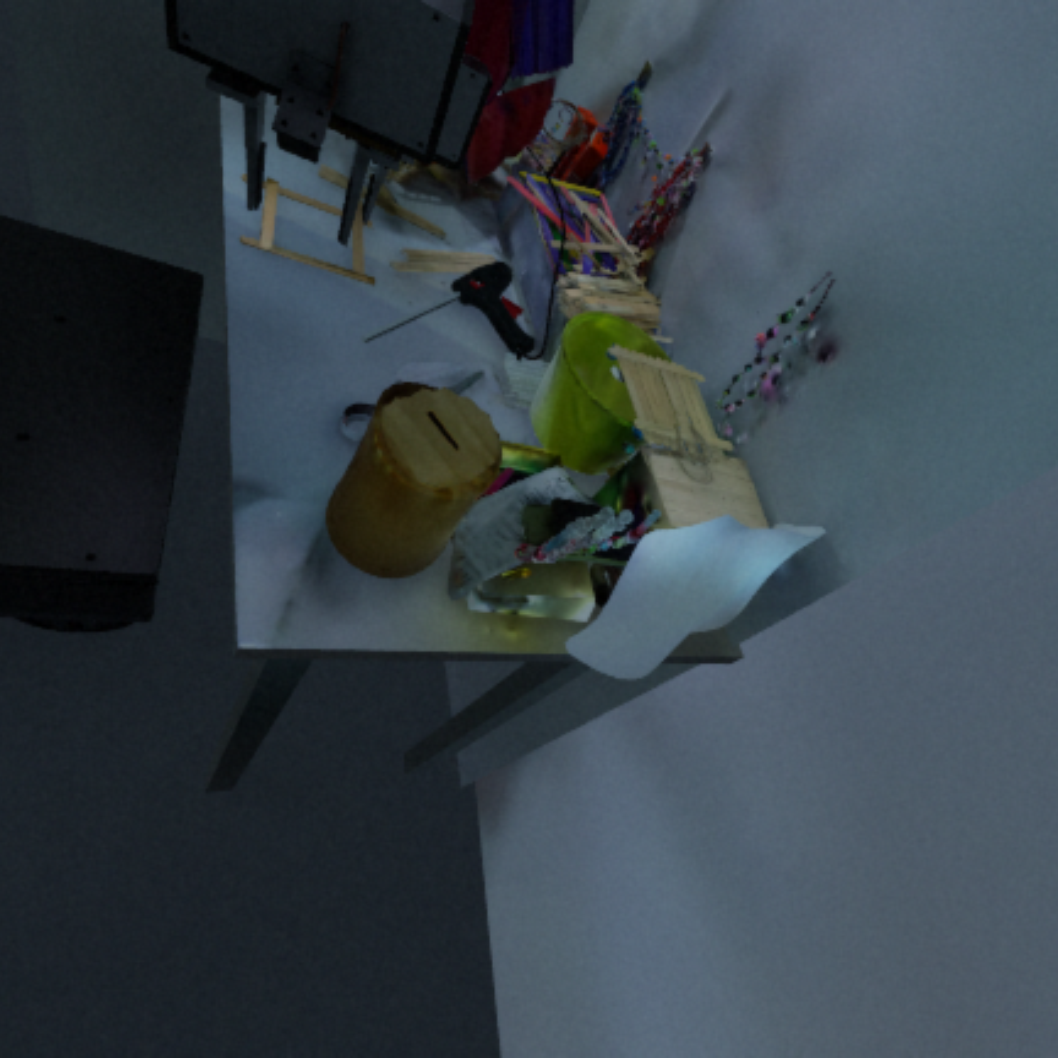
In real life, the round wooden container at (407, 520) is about 14.3 cm long.
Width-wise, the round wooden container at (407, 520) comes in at 8.3 cm.
